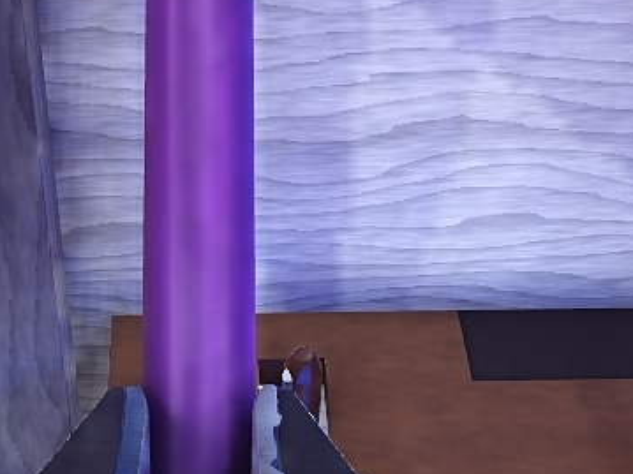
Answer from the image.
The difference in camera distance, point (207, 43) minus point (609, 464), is -0.131 m.
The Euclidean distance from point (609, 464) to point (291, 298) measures 0.061 m.
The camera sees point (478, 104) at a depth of 0.241 m.
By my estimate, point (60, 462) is 0.097 m from the camera.
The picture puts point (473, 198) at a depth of 0.256 m.
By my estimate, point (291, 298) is 0.272 m from the camera.
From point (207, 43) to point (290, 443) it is 0.030 m.
